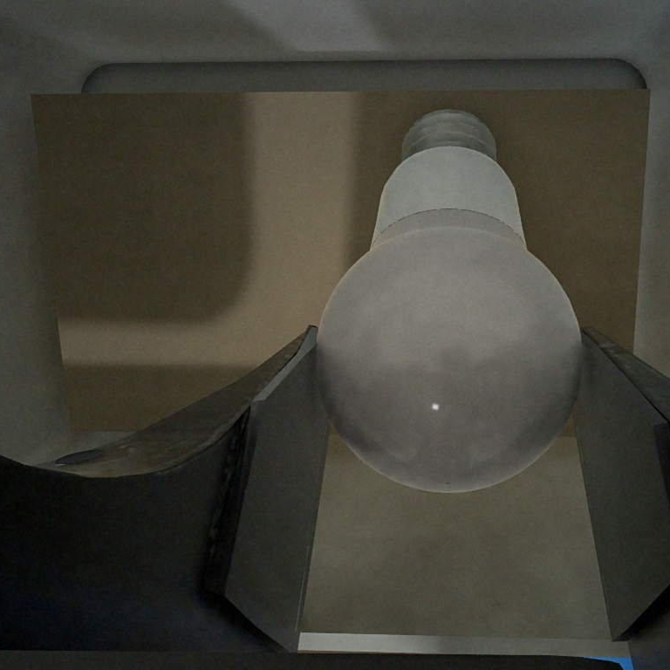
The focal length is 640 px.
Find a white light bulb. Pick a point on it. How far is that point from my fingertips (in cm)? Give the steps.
Where the fingertips would meet: pixel (447, 323), depth ≈ 14.4 cm
White light bulb: pixel (484, 356), depth ≈ 11.2 cm
Ahead = object depth - fingertip depth = 11.2 - 14.4 = -3.2 cm
Right of the fingertips ≈ 0.5 cm
Down from the fingertips ≈ 0.6 cm
Straight-line distance = √(ahead² + right² + down²) = √((-3.2)² + 0.5² + 0.6²) = 3.3 cm
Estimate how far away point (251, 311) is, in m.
0.222
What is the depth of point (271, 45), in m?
0.238
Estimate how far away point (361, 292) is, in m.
0.121
